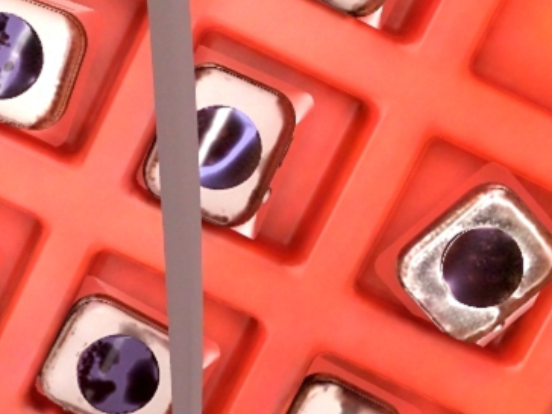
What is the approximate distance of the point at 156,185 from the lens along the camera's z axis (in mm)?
315

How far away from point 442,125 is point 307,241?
0.054 m

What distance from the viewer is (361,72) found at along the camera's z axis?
0.308m

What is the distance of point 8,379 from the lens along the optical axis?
0.322m

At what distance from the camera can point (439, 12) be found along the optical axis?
305mm

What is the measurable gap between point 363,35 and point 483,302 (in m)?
0.091

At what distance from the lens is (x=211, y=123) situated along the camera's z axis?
1.020ft

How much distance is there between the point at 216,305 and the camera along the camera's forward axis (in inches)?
13.12

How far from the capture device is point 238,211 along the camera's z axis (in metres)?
0.317

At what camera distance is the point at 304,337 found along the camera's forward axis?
32.3 cm

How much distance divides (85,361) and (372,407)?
91mm

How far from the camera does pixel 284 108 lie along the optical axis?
31.2 cm

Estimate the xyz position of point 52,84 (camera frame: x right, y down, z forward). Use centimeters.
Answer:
(-6.7, -3.7, 30.8)

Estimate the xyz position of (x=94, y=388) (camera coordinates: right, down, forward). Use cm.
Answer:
(-5.6, 5.6, 32.6)

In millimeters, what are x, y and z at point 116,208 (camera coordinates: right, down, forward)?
(-48, 0, 313)
